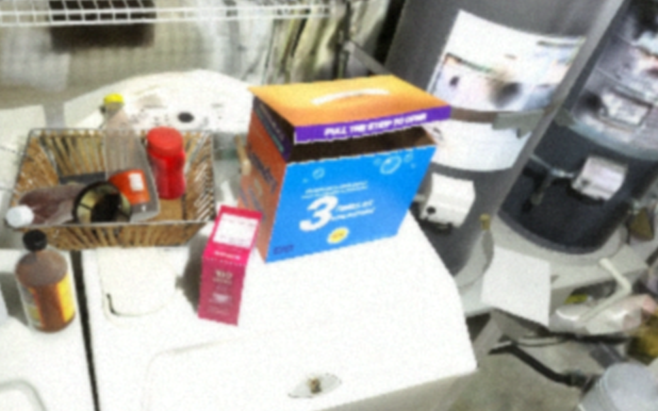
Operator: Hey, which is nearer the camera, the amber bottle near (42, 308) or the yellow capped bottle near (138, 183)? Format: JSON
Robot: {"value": "amber bottle"}
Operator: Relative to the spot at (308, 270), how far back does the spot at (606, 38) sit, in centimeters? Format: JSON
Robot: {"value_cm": 60.7}
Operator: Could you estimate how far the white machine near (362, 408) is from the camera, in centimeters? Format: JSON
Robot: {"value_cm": 97.8}
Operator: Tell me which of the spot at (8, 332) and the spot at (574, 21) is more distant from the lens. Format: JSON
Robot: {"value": "spot at (574, 21)"}
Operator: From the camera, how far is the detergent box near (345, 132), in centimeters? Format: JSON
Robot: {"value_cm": 86.0}
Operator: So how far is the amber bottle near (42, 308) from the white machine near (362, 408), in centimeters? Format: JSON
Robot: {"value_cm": 55.6}
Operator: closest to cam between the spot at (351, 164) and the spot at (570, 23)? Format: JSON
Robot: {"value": "spot at (351, 164)"}
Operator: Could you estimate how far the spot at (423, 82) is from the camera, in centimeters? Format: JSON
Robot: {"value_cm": 136.7}
